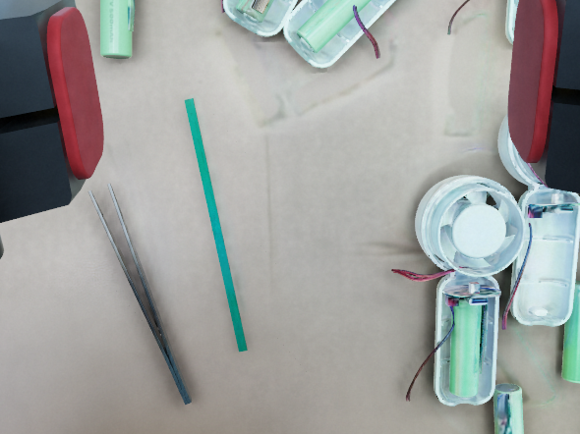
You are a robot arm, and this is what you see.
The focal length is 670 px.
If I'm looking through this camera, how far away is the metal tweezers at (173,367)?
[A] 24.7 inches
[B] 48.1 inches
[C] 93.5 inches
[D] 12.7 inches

D

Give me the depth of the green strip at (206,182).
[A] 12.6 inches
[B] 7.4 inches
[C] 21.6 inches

A

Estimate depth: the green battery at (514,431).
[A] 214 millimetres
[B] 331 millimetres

B

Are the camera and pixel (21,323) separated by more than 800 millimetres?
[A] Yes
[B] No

B

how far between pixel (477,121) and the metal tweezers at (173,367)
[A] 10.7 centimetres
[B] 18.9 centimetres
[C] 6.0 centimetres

B

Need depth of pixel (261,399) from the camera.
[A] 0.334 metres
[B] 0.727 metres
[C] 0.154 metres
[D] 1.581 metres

A

